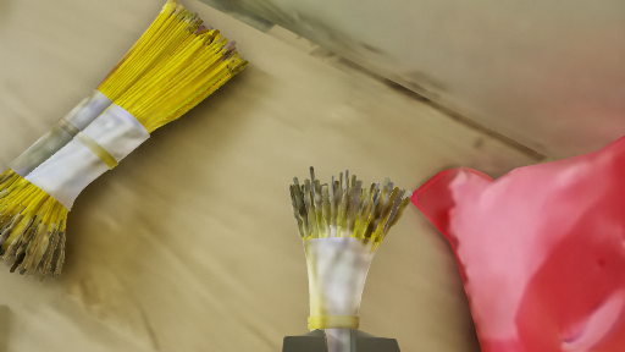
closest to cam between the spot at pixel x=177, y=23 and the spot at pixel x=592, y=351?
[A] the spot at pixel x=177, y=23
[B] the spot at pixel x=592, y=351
B
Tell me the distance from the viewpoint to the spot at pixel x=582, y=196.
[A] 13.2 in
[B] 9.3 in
B
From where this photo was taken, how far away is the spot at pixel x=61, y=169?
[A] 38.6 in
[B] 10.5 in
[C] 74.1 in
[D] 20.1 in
B
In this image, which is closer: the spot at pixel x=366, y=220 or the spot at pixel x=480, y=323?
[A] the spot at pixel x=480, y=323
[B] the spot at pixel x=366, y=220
B
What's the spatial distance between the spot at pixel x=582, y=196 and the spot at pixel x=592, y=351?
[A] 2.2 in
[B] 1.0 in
A
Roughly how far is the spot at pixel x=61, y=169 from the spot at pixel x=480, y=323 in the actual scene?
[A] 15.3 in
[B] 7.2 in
B
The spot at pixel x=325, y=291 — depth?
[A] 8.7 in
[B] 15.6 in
A
